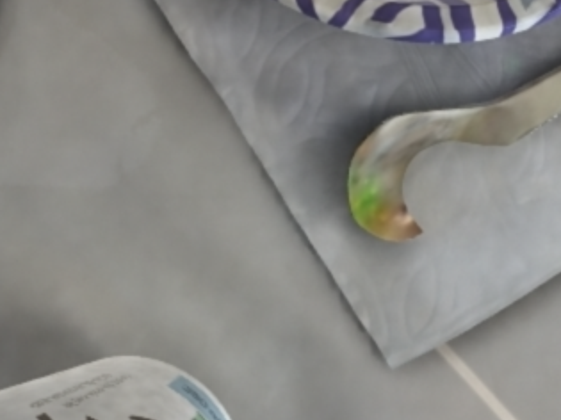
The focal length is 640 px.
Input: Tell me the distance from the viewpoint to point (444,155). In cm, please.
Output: Point (444,155) appears at a camera distance of 19.9 centimetres.
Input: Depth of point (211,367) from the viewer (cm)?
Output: As far as I can tell, point (211,367) is 20.9 centimetres from the camera.
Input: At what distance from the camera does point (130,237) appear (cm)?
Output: Seen from the camera, point (130,237) lies at a depth of 21.1 centimetres.
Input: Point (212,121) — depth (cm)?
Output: From where the picture was taken, point (212,121) is about 20.9 centimetres away.
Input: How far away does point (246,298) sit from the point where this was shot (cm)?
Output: The depth of point (246,298) is 20.9 centimetres.
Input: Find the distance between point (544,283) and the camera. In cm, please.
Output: The picture puts point (544,283) at a depth of 20.2 centimetres.
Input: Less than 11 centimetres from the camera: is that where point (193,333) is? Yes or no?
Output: no
